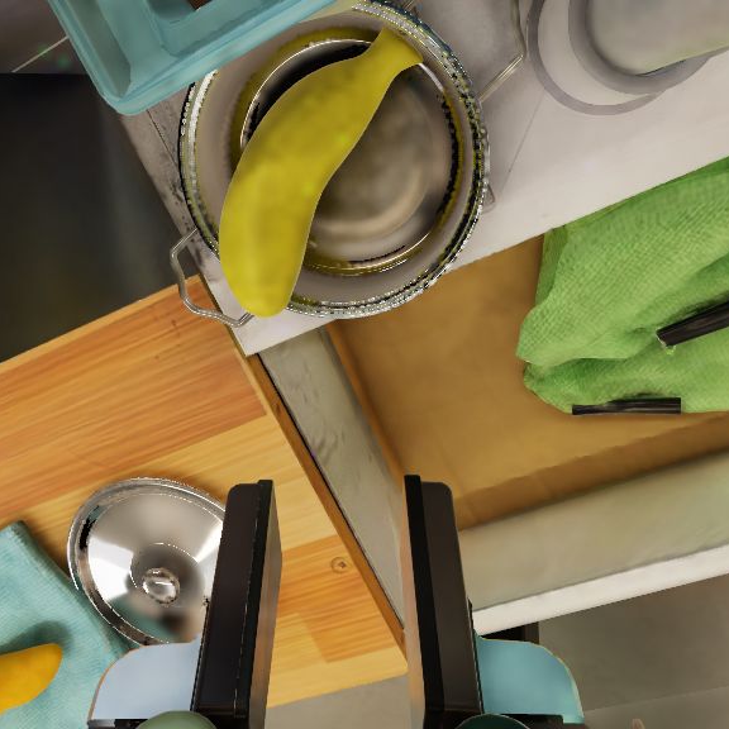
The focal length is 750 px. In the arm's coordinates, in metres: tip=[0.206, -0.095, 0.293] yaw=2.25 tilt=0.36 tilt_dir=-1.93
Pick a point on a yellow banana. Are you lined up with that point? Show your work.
Yellow banana: at (285, 143)
Going straight down, the gripper lands at: (456, 230)
Error right in the image ≈ -0.044 m
Error up in the image ≈ 0.050 m
Image right, in the arm's axes = (cos(yaw), sin(yaw)) = (cos(2.25), sin(2.25)) = (-0.628, 0.778)
Image up, in the arm's axes = (-sin(yaw), cos(yaw)) = (-0.778, -0.628)
Move = error right × image right + error up × image up = -0.044 × (-0.628, 0.778) + 0.050 × (-0.778, -0.628) = (-0.011, -0.066) m
Target = tip + move = (0.206, -0.095) + (-0.011, -0.066) = (0.195, -0.161) m
Length of the move = √((-0.011)² + (-0.066)²) = 0.067 m
Lined up (within 0.02 m)? 0.067 ≥ 0.02, so no
